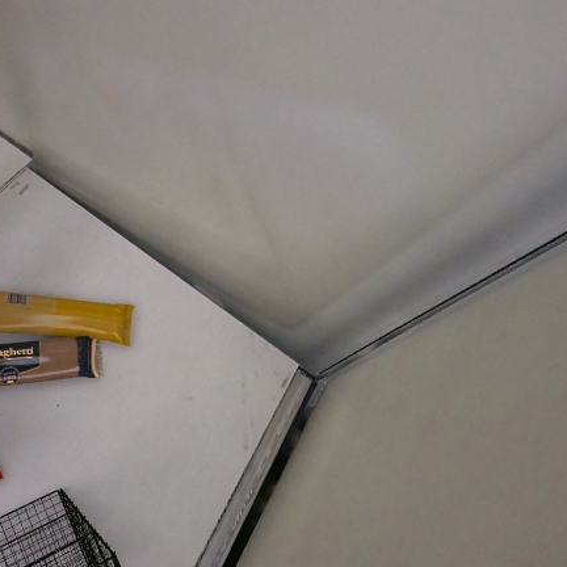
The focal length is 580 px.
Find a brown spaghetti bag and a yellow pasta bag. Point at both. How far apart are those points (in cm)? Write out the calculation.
Brown spaghetti bag: pixel (29, 362), depth ≈ 99.9 cm
Yellow pasta bag: pixel (8, 316), depth ≈ 101.5 cm
Difference across the image ≈ 9.0 cm
Depth difference = 101.5 − 99.9 = 1.6 cm
Total distance = √(difference across the image² + depth difference²) = √(9.0² + 1.6²) = 9.1 cm
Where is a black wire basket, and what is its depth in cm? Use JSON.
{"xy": [88, 544], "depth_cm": 87.4}
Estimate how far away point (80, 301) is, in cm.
108.8
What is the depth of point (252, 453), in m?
1.133
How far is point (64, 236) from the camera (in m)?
1.153
